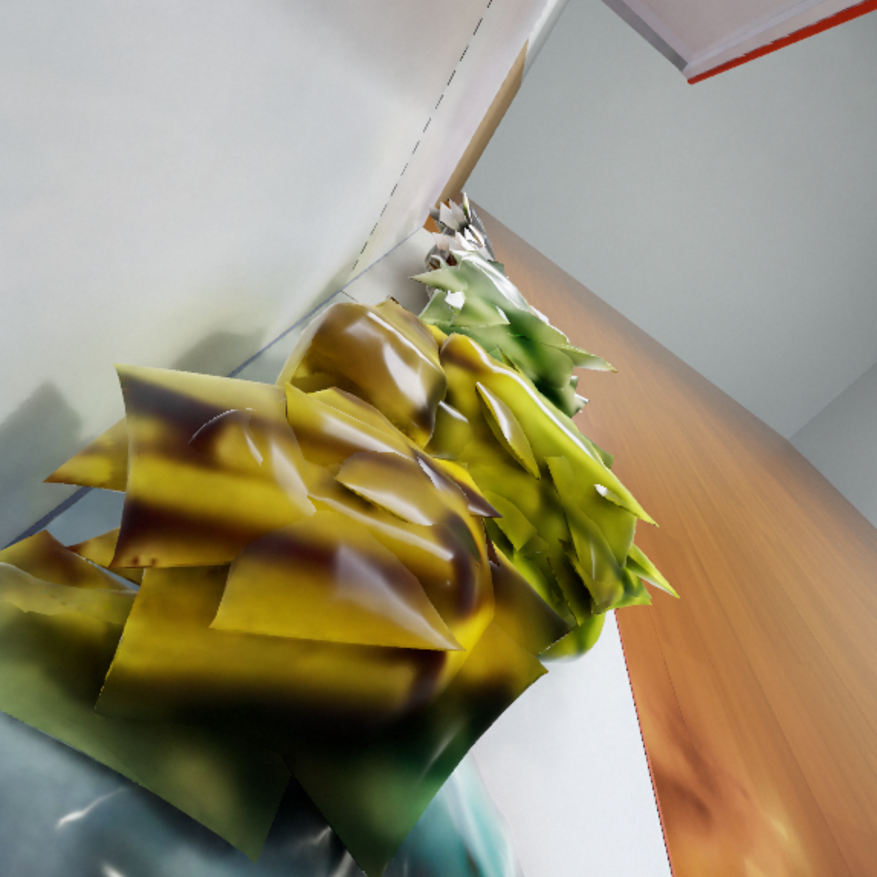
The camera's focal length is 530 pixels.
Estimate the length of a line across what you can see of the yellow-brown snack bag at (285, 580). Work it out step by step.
Real size ≈ 13.1 cm
Edge pixels: (160, 796), (383, 415)
Size in the image = sqrt((383 - 160)^2 + (796 - 415)^2) = 441 px
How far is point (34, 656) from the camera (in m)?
0.111
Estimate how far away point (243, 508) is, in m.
0.123
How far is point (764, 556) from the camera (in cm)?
155.4
